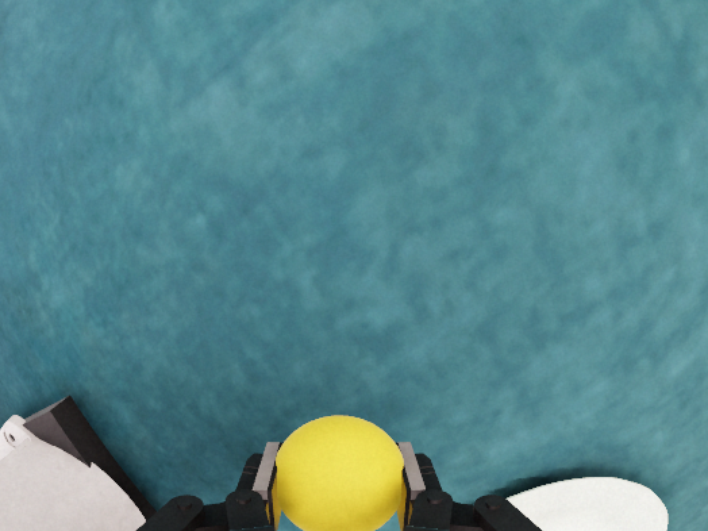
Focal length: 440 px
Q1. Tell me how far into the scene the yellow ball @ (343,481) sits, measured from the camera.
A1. Approximately 13.2 cm

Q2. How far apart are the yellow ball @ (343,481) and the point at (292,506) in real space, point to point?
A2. Approximately 2.2 cm

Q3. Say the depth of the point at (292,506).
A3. Approximately 13.5 cm

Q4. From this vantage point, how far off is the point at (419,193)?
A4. Approximately 21.1 cm

